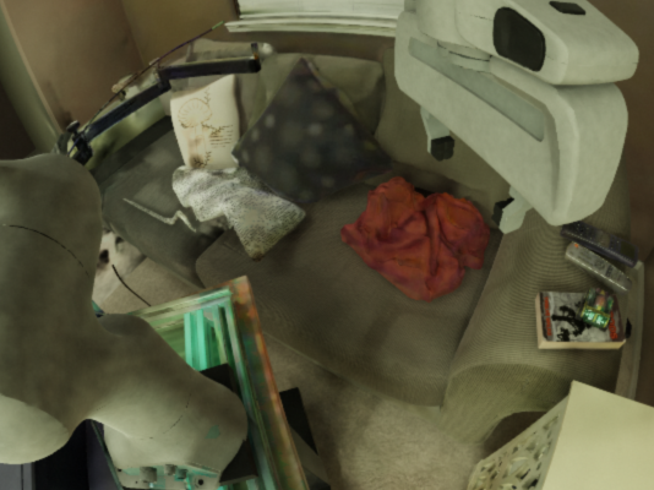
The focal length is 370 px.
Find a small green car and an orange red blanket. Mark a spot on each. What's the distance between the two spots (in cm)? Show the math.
Small green car: at (600, 320), depth ≈ 51.1 cm
Orange red blanket: at (403, 240), depth ≈ 99.4 cm
Gap across the image ≈ 30.5 cm
Depth gap = 99.4 − 51.1 = 48.3 cm
Distance = √(gap across the image² + depth gap²) = √(30.5² + 48.3²) = 57.1 cm
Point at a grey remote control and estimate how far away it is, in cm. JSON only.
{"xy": [577, 251], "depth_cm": 65.7}
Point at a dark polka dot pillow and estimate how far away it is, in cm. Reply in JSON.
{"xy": [309, 163], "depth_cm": 123.2}
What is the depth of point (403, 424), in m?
1.13
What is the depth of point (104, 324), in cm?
28.6
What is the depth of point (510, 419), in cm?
107.8
